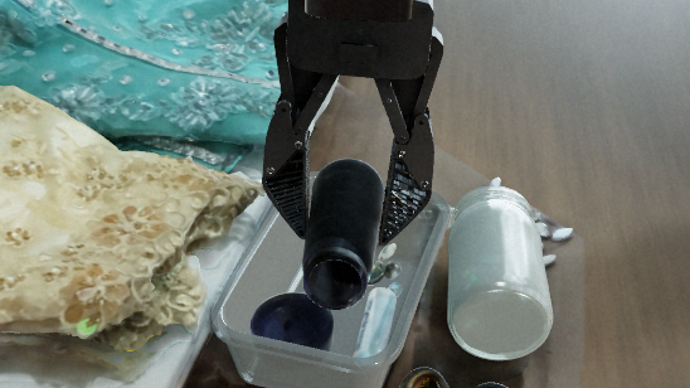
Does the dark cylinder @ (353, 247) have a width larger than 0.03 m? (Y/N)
Y
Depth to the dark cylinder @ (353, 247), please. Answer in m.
Around 0.517 m
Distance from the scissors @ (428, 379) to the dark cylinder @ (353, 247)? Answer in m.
Around 0.108 m
